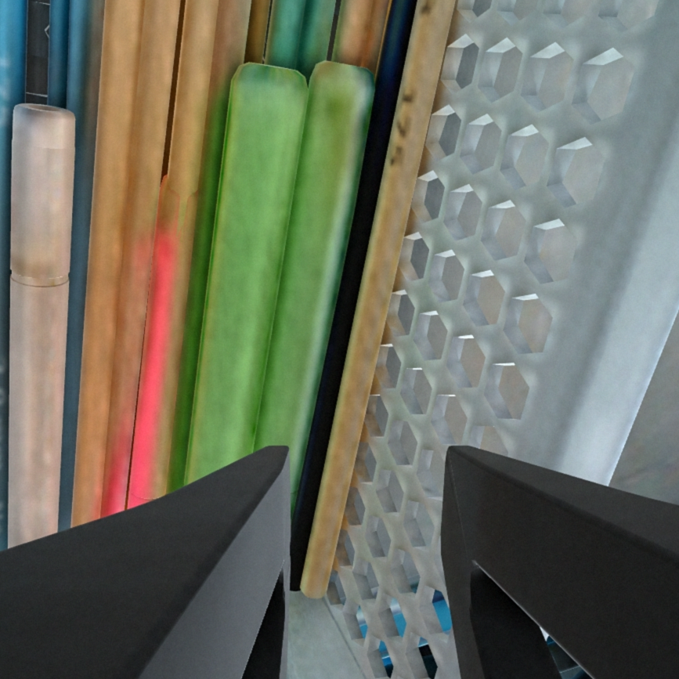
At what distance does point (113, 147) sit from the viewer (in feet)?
0.456

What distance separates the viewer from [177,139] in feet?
0.467

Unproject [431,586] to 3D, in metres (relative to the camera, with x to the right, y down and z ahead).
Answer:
(0.020, 0.054, 0.151)

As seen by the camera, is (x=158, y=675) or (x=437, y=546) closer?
(x=158, y=675)

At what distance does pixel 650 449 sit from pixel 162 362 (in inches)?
6.48

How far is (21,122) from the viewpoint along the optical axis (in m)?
0.129

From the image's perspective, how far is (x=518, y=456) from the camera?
0.415 ft

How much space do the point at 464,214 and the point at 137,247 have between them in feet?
0.280

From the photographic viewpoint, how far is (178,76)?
140mm

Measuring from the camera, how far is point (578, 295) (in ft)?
0.372

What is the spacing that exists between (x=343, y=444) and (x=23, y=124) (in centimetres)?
10.1

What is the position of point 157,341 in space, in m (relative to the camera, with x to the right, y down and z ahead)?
(-0.043, 0.001, 0.159)

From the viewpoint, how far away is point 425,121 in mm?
143

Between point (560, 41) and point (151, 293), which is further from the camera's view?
point (151, 293)

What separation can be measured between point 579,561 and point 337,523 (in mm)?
143

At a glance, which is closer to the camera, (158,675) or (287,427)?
(158,675)

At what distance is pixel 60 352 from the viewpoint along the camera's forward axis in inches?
6.01

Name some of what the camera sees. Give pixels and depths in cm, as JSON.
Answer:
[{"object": "light green pen", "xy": [270, 159], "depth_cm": 14.2}, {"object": "white basket", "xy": [612, 289], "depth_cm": 10.7}, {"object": "orange-brown pencil", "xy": [107, 204], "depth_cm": 14.3}]
